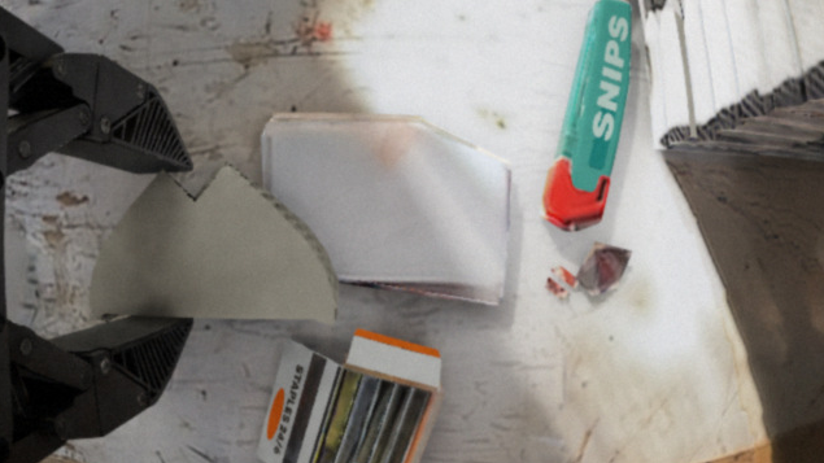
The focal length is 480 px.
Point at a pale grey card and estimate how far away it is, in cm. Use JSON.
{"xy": [165, 237], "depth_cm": 17.4}
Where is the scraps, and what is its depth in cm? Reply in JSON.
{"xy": [592, 278], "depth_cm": 20.4}
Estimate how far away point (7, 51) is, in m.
0.064
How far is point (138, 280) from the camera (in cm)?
17.5
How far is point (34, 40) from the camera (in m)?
0.093
